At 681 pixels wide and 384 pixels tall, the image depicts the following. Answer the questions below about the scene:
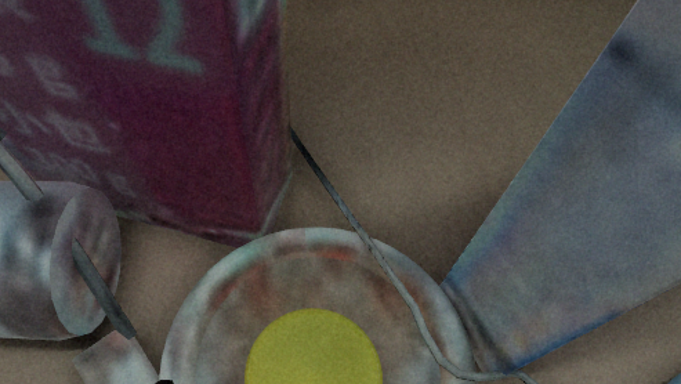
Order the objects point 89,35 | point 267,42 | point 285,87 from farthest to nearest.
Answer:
point 285,87 > point 267,42 > point 89,35

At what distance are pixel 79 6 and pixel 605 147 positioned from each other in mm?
109

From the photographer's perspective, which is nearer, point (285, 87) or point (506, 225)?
point (506, 225)

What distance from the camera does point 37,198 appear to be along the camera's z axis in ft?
0.439

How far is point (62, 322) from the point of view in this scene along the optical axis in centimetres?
13.3

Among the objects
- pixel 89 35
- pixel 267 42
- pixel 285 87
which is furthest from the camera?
pixel 285 87

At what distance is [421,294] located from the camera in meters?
0.164

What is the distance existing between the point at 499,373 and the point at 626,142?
0.309 ft

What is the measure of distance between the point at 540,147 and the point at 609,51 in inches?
0.99

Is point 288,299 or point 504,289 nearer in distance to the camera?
point 504,289

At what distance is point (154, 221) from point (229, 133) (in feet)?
0.269

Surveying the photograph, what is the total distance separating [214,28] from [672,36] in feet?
0.252

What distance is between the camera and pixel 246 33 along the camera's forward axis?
10.9cm

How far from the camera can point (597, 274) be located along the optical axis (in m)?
0.102

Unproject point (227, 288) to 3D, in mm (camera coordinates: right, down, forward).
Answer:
(-41, 35, 162)

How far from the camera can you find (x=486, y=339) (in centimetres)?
15.5

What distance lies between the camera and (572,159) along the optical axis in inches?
3.84

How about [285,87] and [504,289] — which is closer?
[504,289]

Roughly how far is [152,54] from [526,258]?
103 mm

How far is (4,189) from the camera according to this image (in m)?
0.138

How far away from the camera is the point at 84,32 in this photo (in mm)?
104

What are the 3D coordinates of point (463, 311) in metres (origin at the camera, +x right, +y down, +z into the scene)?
(0.041, 0.042, 0.163)

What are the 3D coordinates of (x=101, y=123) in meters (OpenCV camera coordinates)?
(-0.071, -0.020, 0.134)
